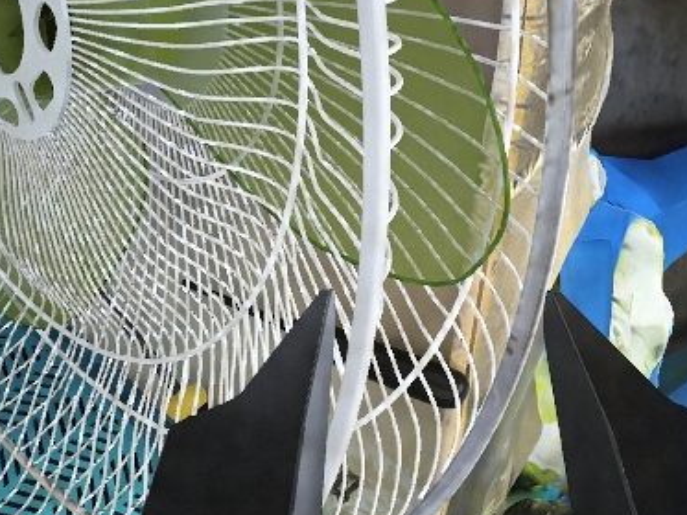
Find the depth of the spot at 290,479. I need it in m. Maybe 0.073 m.
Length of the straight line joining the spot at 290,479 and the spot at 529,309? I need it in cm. It's about 11.7 cm.
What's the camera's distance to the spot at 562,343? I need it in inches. Depth: 3.9 in.
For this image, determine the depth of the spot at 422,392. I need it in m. 0.331 m from the camera.
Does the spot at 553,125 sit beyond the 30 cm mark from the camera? nope
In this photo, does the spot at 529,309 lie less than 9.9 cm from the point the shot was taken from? nope
